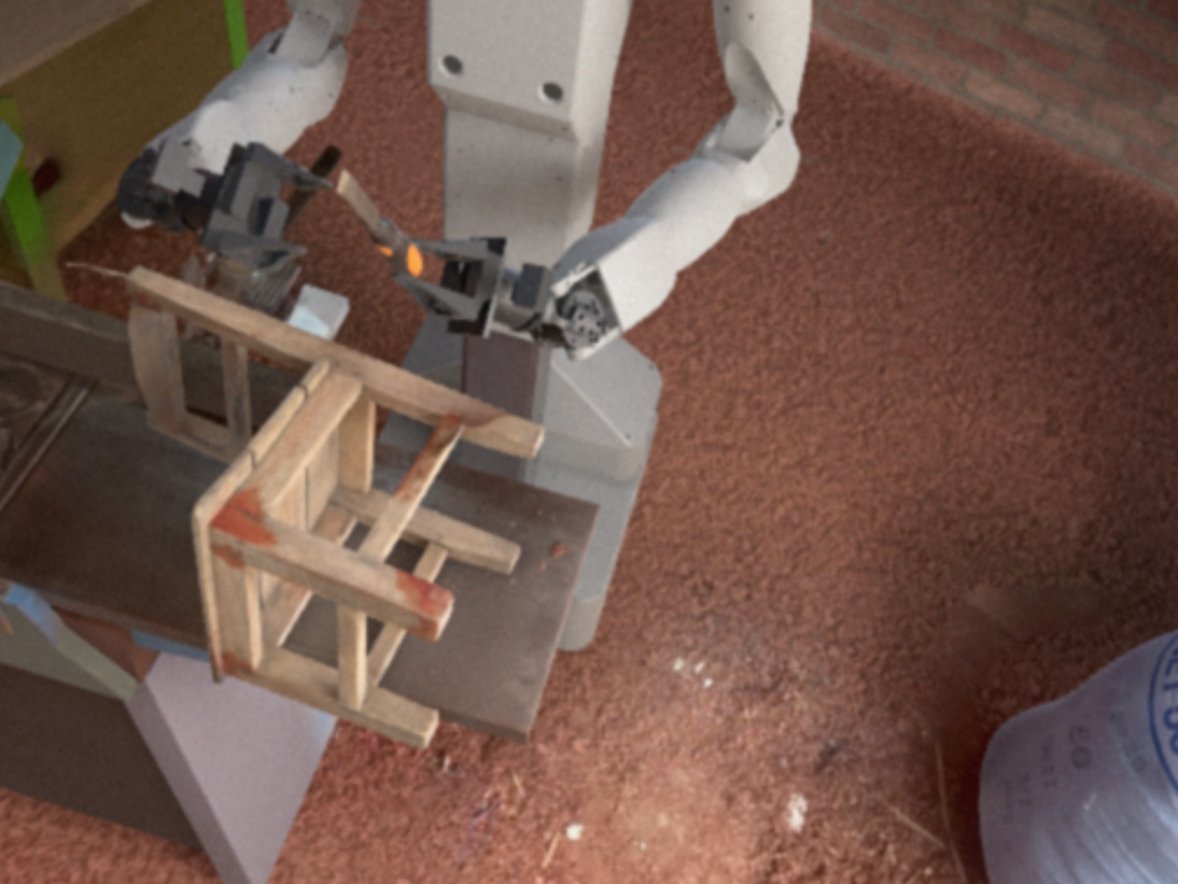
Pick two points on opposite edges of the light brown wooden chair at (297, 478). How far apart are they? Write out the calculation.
Actual span ≈ 40.0 cm
Opposite edges: (217, 685), (349, 347)
Span in pixels = sqrt((349 - 217)^2 + (685 - 347)^2) = 363 px
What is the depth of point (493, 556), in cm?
144.4
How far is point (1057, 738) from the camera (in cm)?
190.4
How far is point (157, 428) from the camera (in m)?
1.493
